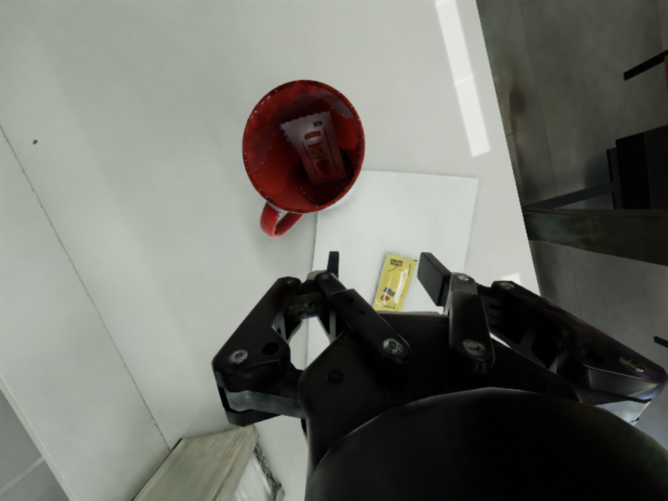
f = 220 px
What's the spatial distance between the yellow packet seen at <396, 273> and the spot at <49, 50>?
~20.1 in
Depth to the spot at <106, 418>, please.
That's 12.1 in.
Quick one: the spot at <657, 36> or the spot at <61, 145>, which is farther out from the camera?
The spot at <657, 36>.
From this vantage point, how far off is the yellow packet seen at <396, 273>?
Estimated at 10.5 in.
